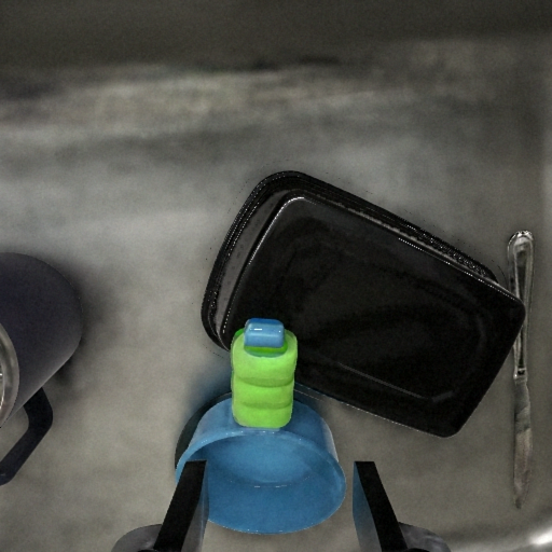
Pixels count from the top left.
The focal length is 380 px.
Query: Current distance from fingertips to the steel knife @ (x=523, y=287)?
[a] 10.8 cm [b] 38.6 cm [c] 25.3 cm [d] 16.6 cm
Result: c
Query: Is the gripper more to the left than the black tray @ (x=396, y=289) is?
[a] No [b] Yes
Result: b
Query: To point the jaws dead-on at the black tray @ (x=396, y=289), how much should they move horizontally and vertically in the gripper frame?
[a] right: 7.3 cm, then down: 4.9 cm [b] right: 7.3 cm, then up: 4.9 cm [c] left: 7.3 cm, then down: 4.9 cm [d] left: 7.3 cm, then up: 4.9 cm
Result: b
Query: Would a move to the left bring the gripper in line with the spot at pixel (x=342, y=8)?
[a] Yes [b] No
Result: b
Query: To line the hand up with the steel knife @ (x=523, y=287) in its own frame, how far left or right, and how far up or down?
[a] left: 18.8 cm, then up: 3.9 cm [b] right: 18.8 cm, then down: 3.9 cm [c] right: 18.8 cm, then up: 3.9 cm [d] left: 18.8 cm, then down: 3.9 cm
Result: c
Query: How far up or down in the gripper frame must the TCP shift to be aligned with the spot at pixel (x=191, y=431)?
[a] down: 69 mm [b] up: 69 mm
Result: a
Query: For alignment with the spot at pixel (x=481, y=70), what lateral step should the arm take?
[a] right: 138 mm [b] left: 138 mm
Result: a
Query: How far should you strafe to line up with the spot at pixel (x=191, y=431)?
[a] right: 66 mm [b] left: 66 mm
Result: b
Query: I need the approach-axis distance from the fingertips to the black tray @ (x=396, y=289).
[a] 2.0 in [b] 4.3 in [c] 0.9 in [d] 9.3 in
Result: b
